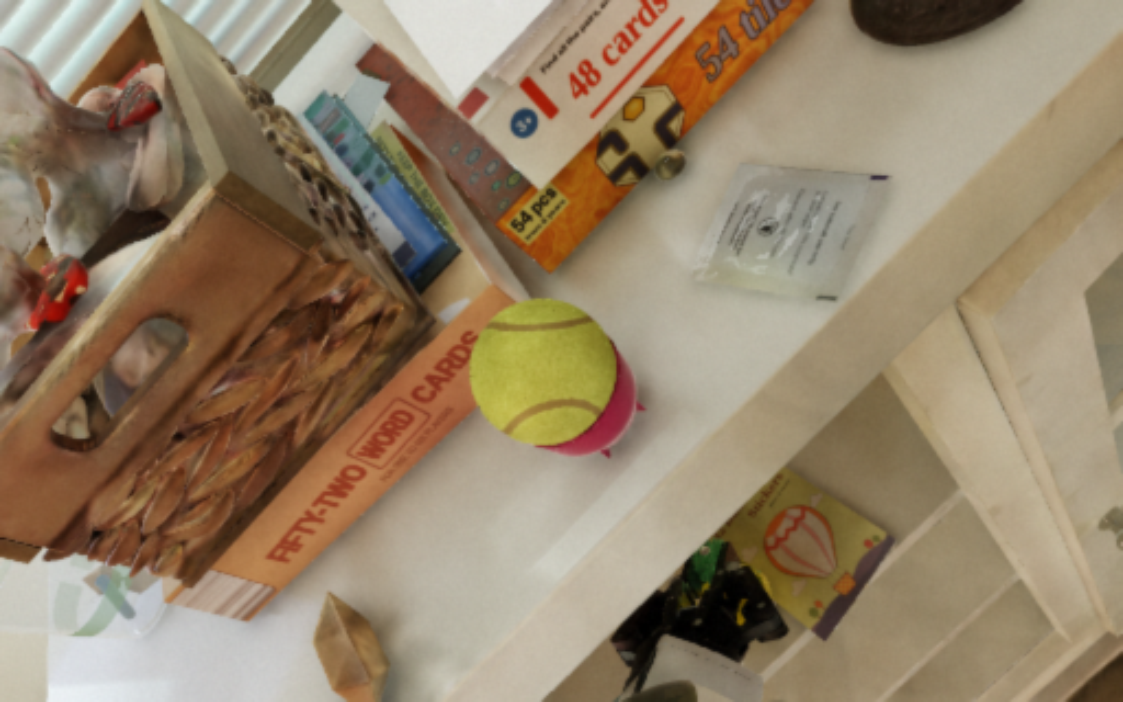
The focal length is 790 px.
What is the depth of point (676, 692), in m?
0.38
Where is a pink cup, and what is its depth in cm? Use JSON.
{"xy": [624, 417], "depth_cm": 34.6}
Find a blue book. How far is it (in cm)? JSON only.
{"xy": [338, 130], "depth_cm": 54.9}
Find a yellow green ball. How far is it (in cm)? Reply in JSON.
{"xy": [547, 376], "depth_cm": 31.3}
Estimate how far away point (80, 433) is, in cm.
41.8
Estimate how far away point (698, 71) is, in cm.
41.3
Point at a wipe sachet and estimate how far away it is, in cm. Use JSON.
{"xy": [749, 235], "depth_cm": 37.3}
